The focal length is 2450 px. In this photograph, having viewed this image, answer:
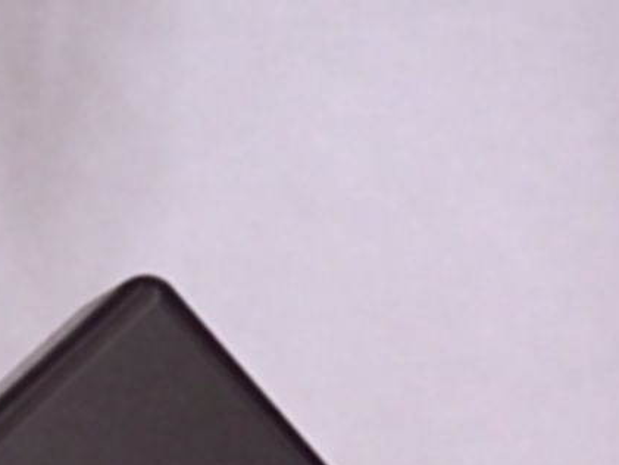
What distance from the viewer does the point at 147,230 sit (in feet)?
1.894

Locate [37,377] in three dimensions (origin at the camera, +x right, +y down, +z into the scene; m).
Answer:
(-0.028, 0.015, 0.255)

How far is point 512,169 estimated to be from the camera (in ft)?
1.954

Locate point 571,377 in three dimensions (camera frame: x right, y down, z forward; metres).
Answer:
(0.060, 0.033, 0.572)

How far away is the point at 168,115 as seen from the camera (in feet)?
1.943

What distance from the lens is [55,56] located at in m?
0.596

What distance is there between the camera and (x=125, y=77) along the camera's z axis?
1.954 ft

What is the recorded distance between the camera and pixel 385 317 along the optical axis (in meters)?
0.574

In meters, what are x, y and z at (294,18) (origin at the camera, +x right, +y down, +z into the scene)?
(-0.004, -0.053, 0.609)

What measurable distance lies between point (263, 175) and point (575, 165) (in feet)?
0.250

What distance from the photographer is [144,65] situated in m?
0.598

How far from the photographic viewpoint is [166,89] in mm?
595

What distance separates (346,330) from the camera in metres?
0.571

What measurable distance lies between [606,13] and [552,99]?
0.030 m
